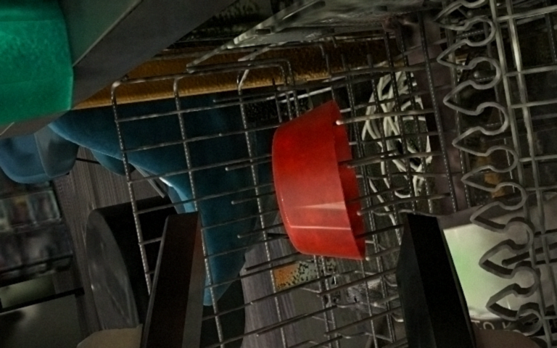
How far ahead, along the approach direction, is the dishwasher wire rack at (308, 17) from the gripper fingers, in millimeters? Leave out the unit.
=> 305
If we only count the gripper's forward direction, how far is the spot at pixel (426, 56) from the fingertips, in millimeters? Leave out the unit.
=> 283
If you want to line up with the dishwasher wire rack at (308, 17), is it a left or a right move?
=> right
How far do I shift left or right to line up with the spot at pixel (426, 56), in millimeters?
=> right 97
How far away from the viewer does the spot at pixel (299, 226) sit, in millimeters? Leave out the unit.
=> 427
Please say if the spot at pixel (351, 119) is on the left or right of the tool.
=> right
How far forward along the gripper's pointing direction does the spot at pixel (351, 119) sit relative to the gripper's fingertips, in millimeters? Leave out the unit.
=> 228
